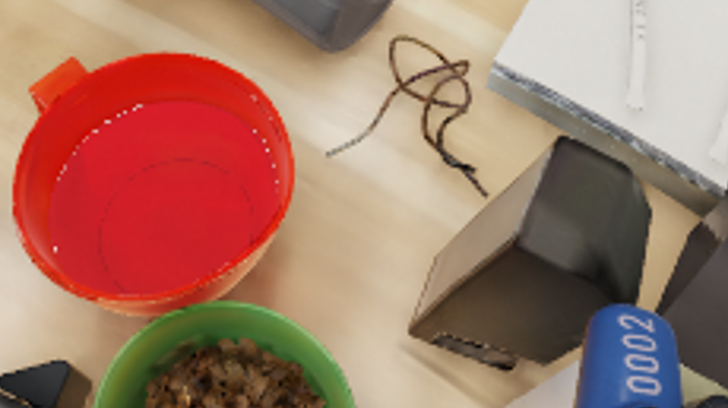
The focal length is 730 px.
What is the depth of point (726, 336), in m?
0.378
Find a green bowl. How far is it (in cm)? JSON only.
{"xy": [264, 327], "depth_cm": 35.4}
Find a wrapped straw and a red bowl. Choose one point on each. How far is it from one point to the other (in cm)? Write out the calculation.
Wrapped straw: at (637, 74), depth ≈ 41.0 cm
Red bowl: at (159, 200), depth ≈ 38.1 cm
Difference across the image ≈ 29.4 cm
Depth difference = 41.0 - 38.1 = 2.9 cm
Straight-line distance = √(difference across the image² + depth difference²) = √(29.4² + 2.9²) = 29.5 cm
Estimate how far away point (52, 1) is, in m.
0.473
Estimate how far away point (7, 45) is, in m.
0.460
